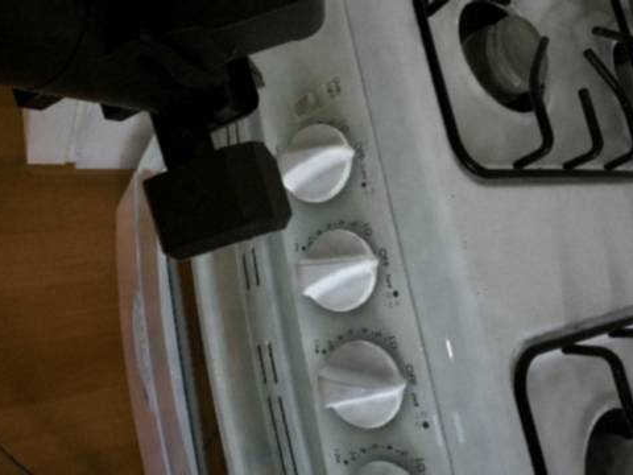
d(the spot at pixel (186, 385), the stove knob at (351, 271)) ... 16.9 inches
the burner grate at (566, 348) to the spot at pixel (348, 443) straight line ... 5.9 inches
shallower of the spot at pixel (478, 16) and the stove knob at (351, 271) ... the stove knob at (351, 271)
